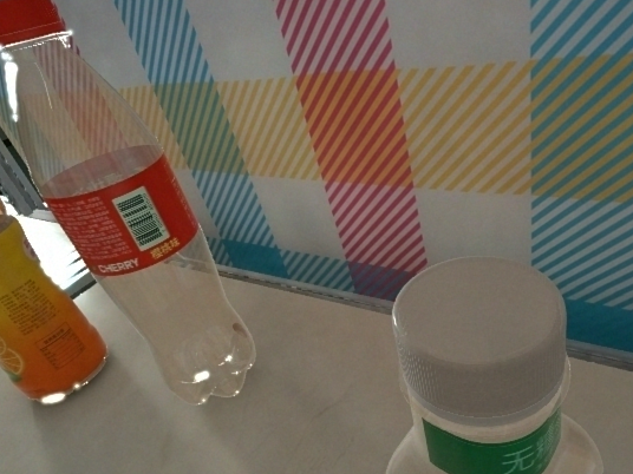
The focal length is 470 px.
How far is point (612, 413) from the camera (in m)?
0.252
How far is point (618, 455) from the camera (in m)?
0.233
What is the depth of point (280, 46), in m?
0.342
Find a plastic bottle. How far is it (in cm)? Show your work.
Position in the image: (181, 290)
Edge pixels: (12, 33), (241, 389)
Size in pixels = √((241 − 12)² + (389 − 33)²) = 423 px
Real size ≈ 21.8 cm
Distance = focal length × real size / size in pixels = 470 × 21.8 / 423 = 24.2 cm
